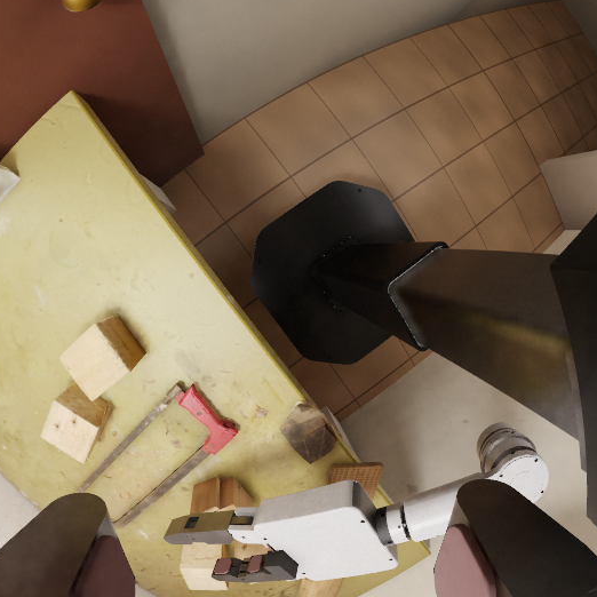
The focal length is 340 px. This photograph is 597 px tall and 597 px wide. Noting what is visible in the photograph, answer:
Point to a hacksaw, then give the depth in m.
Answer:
[212, 444], 0.474 m

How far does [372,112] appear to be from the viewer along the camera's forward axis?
4.099ft

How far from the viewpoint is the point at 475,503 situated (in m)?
0.073

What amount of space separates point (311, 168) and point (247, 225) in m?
0.331

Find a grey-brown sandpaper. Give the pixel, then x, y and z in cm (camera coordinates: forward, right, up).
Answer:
(320, 434), at (52.3, 3.8, -21.9)

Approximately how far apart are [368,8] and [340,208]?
69.1cm

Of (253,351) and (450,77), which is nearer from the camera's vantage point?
(253,351)

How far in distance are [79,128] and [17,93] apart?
0.120 m

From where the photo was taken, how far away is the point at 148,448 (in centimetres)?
48.5

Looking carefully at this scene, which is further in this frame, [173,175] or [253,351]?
[173,175]

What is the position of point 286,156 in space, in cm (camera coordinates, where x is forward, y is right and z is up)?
(122.6, -4.0, 54.4)

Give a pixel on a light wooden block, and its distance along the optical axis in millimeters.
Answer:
[66, 428], 384 millimeters

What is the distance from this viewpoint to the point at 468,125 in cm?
131.7

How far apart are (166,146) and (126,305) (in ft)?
2.087

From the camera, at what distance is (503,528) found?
6.1 cm

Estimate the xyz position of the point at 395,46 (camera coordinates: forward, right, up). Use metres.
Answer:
(1.219, 0.449, 1.151)

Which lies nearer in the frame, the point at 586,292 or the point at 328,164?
the point at 586,292

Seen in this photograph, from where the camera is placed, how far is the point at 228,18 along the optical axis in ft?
1.768

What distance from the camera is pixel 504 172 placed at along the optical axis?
4.512 ft

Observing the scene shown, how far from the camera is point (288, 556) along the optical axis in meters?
0.323
